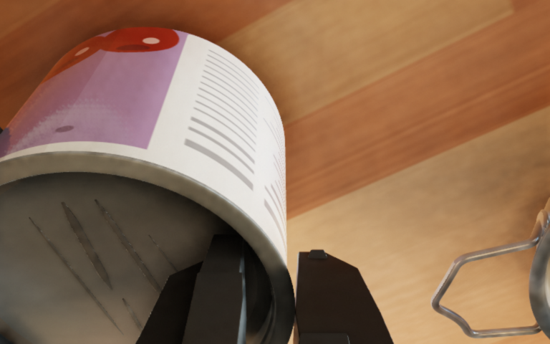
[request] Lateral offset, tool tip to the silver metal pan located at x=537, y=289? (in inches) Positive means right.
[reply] 2.8
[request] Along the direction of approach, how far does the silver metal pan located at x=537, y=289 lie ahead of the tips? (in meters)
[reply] 0.034
